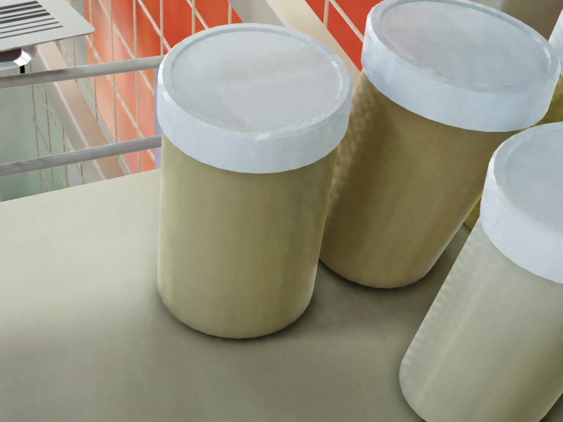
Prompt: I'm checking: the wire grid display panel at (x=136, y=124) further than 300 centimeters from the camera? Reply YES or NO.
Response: NO

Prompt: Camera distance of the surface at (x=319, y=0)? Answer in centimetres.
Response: That's 81.1 centimeters.

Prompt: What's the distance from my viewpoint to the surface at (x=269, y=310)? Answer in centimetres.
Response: That's 39.6 centimeters.

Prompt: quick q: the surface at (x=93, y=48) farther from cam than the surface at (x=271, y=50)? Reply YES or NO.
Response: YES

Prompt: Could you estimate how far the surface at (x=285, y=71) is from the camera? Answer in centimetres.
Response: Its depth is about 37.3 centimeters.

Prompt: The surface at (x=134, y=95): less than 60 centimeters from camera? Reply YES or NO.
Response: NO

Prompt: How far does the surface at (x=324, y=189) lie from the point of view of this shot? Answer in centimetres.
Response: Depth: 38.0 centimeters.

